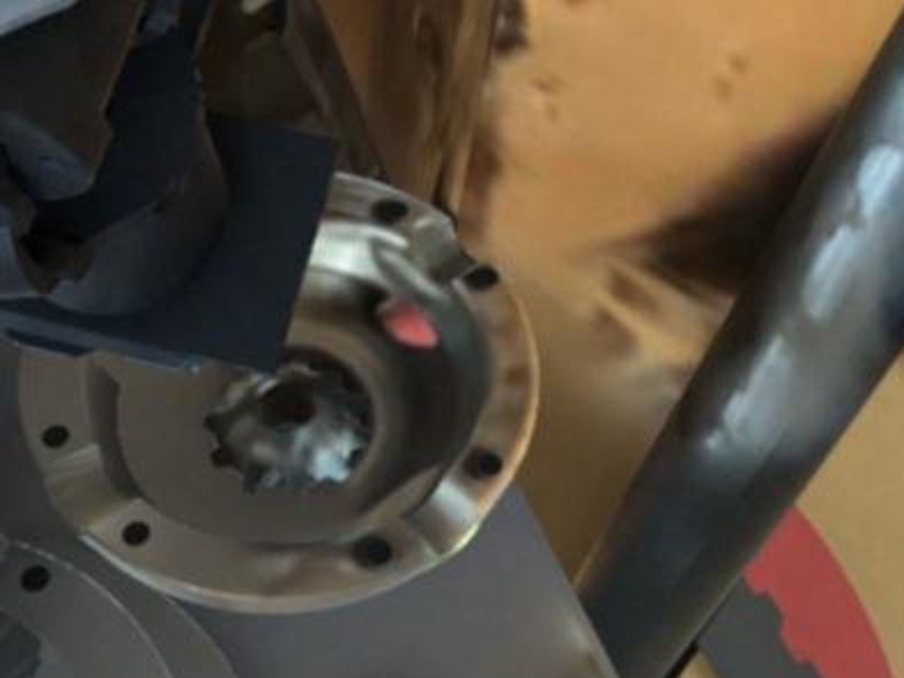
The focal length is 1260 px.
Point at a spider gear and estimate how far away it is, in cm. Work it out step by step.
Location: (247, 453)
Edges: (212, 454), (363, 409)
Apparent span = sqrt((363 - 212)^2 + (454 - 409)^2) = 158 px
True span: about 5.5 cm
Distance from the camera = focal length * true span / apparent span = 1260 * 5.5 / 158 = 43.9 cm
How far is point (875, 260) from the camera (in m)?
0.637
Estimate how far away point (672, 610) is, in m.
0.916
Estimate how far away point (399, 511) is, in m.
0.417
